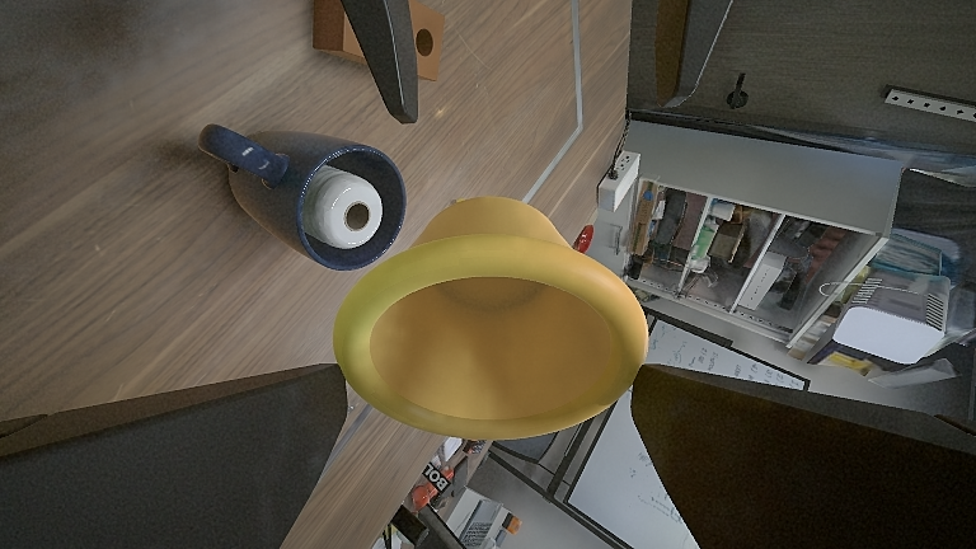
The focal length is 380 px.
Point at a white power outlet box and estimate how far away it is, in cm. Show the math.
Position in the image: (622, 183)
Edges: (600, 208), (634, 152)
Size in pixels = sqrt((634 - 600)**2 + (208 - 152)**2) = 66 px
Actual size ~ 15.6 cm
Depth = focal length * actual size / size in pixels = 380 * 15.6 / 66 = 89.8 cm
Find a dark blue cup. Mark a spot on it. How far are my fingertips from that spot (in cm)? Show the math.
Where the fingertips would meet: pixel (494, 383), depth ~ 6.9 cm
Dark blue cup: pixel (270, 196), depth ~ 22.6 cm
Ahead = object depth - fingertip depth = 22.6 - 6.9 = 15.7 cm
Right of the fingertips ~ -13.1 cm
Down from the fingertips ~ -6.6 cm
Total distance = sqrt(ahead**2 + right**2 + down**2) = sqrt(15.7**2 + (-13.1)**2 + (-6.6)**2) = 21.5 cm
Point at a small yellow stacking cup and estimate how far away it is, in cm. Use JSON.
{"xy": [432, 348], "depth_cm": 8.7}
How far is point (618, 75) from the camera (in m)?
0.769
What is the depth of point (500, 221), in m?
0.064
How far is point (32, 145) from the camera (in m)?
0.196
